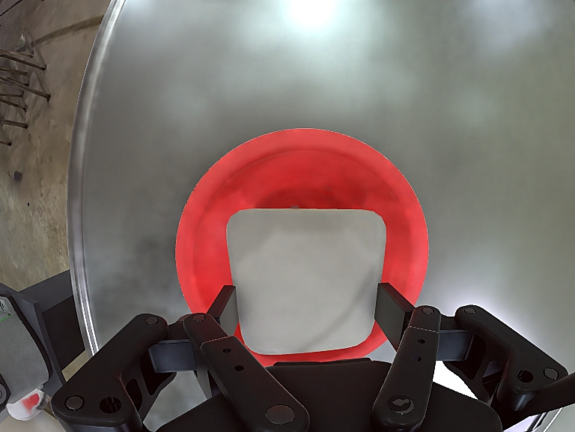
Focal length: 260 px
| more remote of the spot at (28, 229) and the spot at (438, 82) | the spot at (28, 229) |
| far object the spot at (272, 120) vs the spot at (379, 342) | the spot at (272, 120) |
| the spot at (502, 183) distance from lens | 210 millimetres |
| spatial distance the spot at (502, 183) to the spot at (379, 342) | 213 millimetres |
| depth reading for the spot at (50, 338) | 285 millimetres |
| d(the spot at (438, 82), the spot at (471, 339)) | 229 millimetres |
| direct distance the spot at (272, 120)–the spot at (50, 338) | 518 millimetres |
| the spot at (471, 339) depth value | 77 millimetres |
